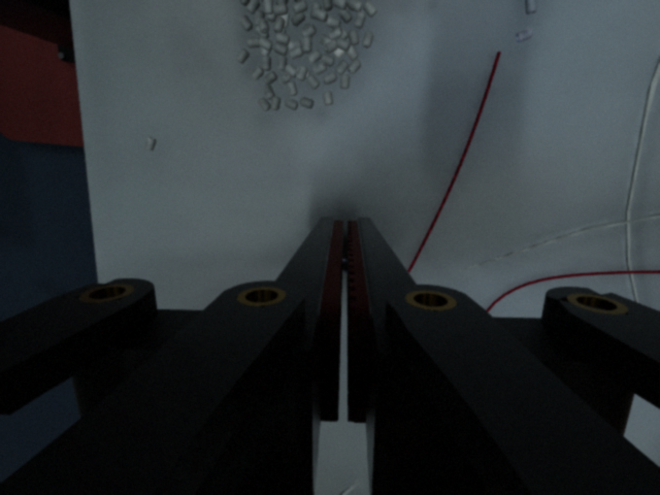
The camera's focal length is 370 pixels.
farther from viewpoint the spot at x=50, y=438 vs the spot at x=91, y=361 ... The spot at x=50, y=438
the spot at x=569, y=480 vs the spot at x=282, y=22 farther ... The spot at x=282, y=22
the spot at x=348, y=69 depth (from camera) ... 4.6 inches
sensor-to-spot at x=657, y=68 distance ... 4.5 inches
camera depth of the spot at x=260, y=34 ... 4.5 inches
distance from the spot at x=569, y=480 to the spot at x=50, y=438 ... 47.8 inches
